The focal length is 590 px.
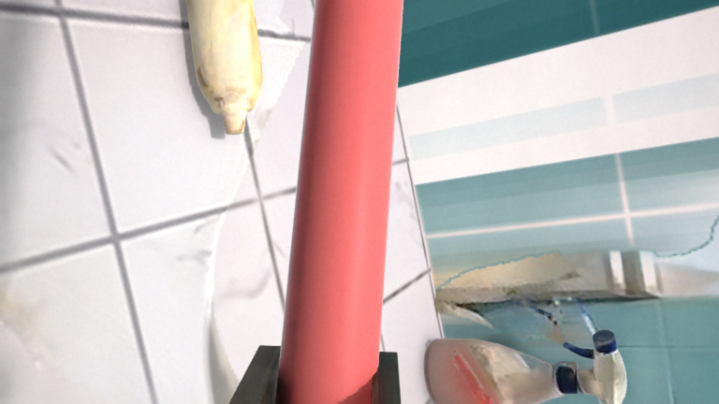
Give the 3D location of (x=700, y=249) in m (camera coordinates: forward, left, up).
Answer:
(0.630, -0.364, -0.050)

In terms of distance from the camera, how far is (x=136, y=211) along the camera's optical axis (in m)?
0.405

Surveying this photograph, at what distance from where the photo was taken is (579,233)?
2.260ft

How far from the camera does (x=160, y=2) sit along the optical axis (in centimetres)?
44.8

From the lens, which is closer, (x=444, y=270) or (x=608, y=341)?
(x=608, y=341)

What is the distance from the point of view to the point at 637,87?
24.91 inches

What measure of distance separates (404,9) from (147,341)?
523mm

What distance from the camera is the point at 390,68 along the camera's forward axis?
0.154 metres

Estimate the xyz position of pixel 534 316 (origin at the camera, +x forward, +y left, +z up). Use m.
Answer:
(0.734, -0.217, -0.142)

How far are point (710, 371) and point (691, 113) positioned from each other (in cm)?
28.3

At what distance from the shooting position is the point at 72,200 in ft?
1.202

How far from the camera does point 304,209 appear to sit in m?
0.145

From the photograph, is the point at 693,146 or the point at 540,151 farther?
the point at 540,151

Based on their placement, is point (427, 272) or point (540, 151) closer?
point (540, 151)

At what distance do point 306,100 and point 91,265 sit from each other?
0.903 ft

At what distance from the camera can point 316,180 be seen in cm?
14.5

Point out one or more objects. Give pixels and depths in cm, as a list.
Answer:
- red broom (351, 168): 14.4 cm

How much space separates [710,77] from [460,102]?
0.266 metres
